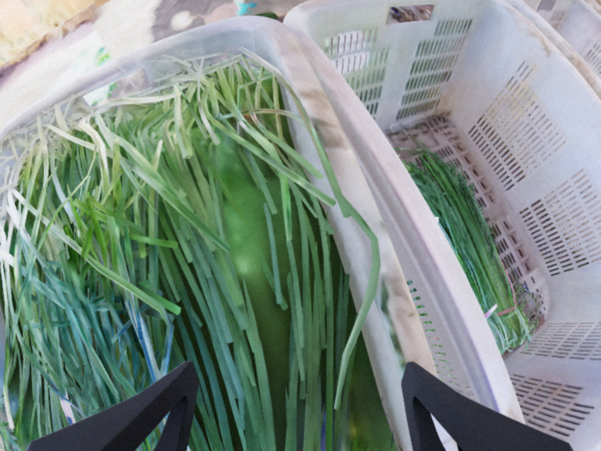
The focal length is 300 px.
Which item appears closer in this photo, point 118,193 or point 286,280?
point 118,193

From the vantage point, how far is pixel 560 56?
0.330 metres

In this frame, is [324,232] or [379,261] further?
[324,232]

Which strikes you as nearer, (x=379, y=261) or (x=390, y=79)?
(x=379, y=261)

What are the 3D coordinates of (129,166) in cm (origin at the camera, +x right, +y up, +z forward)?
(-11.4, 3.9, 17.8)

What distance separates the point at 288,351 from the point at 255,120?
0.210 meters

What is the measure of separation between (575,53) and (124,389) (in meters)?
0.783

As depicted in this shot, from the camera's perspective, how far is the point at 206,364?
20.4cm

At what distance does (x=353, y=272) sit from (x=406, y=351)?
0.081 m

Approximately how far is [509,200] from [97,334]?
782 mm

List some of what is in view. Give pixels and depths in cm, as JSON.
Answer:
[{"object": "white plastic basket", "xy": [422, 250], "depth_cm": 23.0}]

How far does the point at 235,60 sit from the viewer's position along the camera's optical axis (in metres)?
0.323

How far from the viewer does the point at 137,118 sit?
0.343 metres

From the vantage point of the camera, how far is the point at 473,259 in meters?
0.518

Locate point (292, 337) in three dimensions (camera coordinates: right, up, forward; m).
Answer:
(-0.006, -0.085, 0.219)

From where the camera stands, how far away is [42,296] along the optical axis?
175mm

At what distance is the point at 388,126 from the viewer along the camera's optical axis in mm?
670

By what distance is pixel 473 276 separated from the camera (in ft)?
1.645
